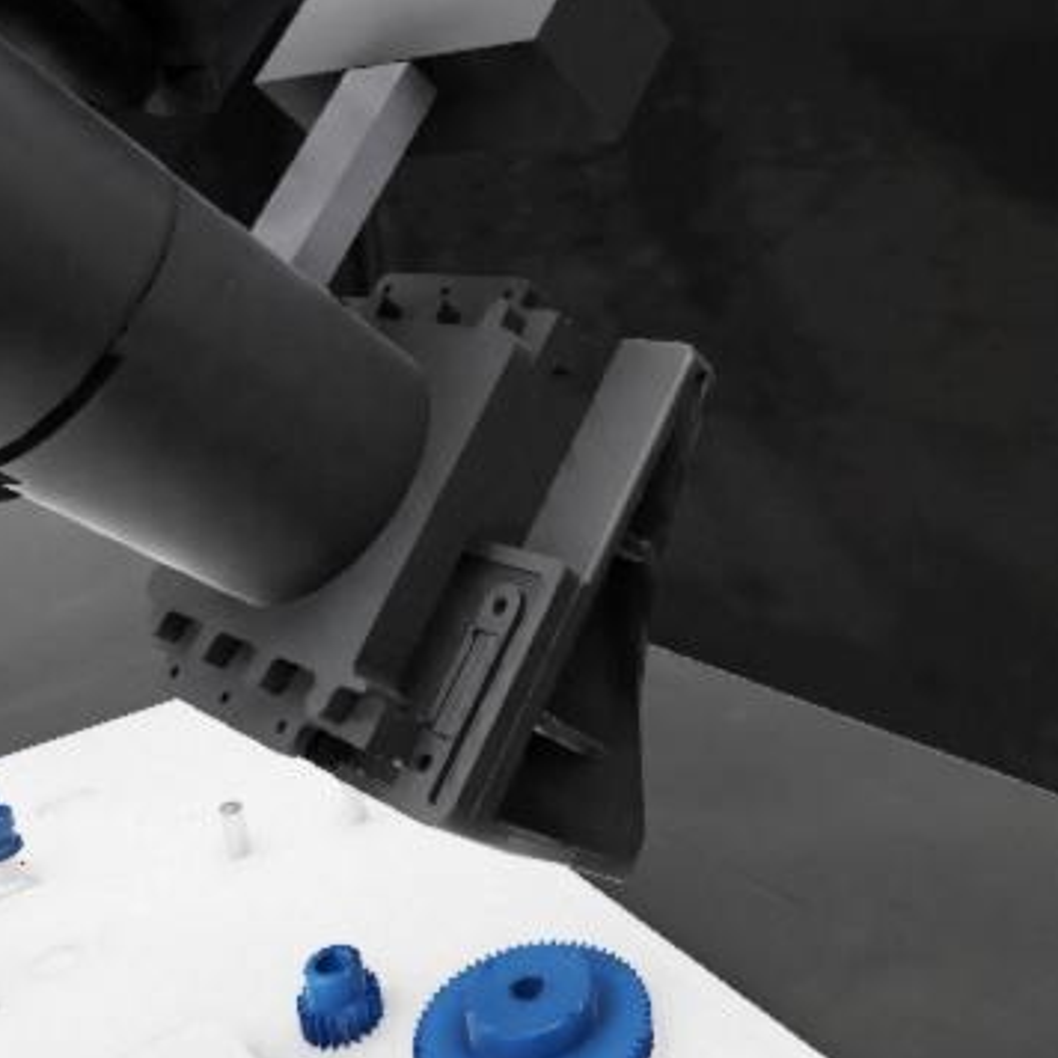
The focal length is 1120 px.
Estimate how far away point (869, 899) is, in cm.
35.8
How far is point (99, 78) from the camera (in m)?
0.177
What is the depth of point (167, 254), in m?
0.165
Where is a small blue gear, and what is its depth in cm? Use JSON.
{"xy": [352, 997], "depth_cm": 30.2}
